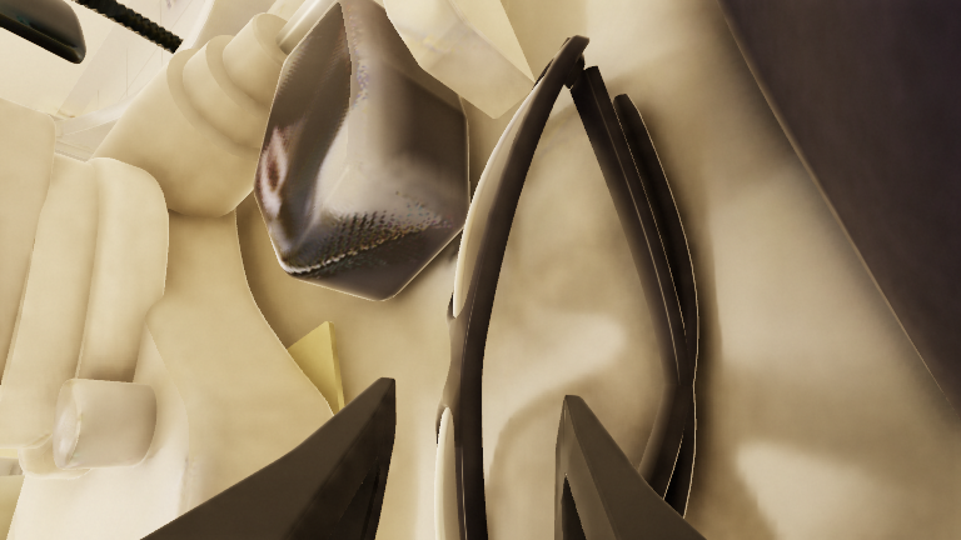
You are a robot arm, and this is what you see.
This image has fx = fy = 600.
Prompt: Camera view: the point at x=205, y=301 left or right of the gripper?
Response: left

Prompt: Would the jaws have to travel up or down in the wrist-cam image to be aimed directly at the black sunglasses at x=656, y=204?
Response: up

Prompt: In the picture from the camera on the wrist, what's the up/down difference between the point at x=773, y=290 and the gripper's direction line?
Response: up 19 mm

Prompt: Along the line the hand is pointing, how far ahead of the fingertips does the black sunglasses lie?
Response: 36 mm

Prompt: In the direction the gripper is pointing, how far off is the point at x=773, y=290?
Response: 18 mm

